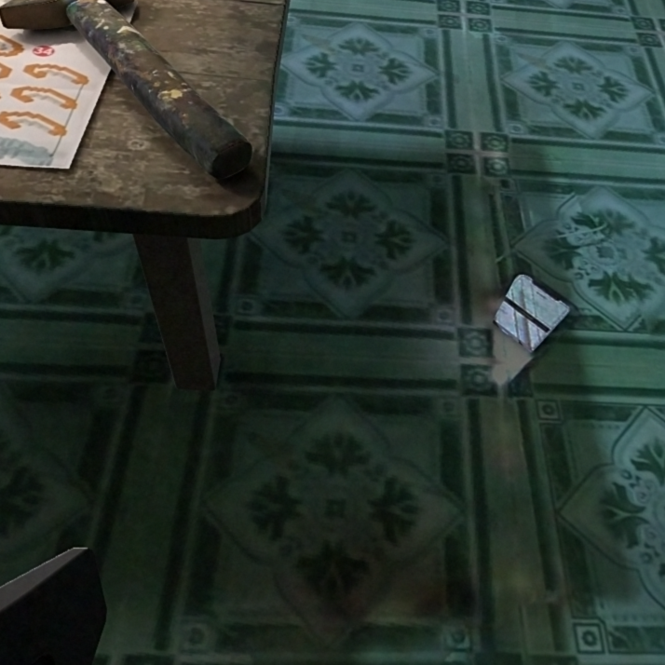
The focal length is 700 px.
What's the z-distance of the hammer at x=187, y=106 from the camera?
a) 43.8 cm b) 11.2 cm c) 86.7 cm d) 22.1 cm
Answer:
a
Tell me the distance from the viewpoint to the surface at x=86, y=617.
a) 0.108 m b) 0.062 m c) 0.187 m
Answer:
a
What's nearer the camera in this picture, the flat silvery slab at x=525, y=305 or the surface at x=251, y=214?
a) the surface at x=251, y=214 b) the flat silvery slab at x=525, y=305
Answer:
a
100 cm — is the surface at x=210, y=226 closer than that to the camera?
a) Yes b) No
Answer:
a
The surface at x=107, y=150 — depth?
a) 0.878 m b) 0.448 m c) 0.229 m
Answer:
b
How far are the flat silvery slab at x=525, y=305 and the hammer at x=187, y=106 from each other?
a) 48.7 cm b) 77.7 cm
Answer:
a
